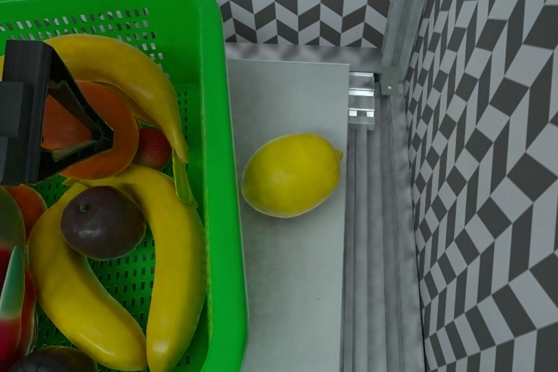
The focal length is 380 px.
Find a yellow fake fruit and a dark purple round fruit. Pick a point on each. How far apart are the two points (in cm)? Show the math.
Yellow fake fruit: pixel (300, 176), depth: about 27.6 cm
Dark purple round fruit: pixel (100, 228), depth: about 25.4 cm
Offset in the image plane: about 14.0 cm
Depth offset = 27.6 - 25.4 = 2.2 cm
Straight-line distance = sqrt(offset in the image plane^2 + depth offset^2) = sqrt(14.0^2 + 2.2^2) = 14.2 cm
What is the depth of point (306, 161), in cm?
27.8
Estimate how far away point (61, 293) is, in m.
0.25
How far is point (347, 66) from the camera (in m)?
0.42
